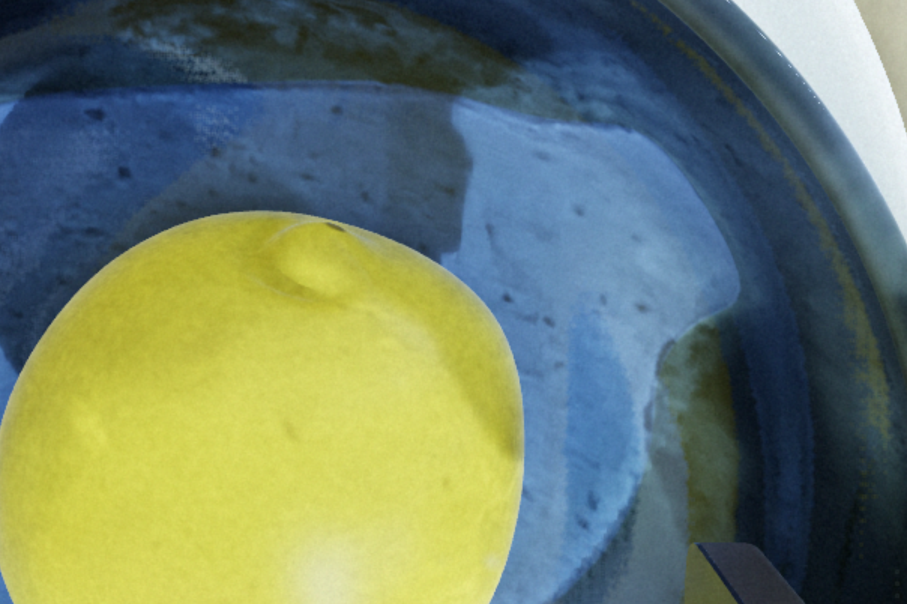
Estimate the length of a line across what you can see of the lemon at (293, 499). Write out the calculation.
Physical span ~ 6.1 cm
Endpoints: (24, 365), (491, 599)
Span in the image = sqrt((491 - 24)**2 + (599 - 365)**2) = 522 px
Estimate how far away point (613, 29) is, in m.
0.107
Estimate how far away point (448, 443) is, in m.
0.101
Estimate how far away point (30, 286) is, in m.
0.148
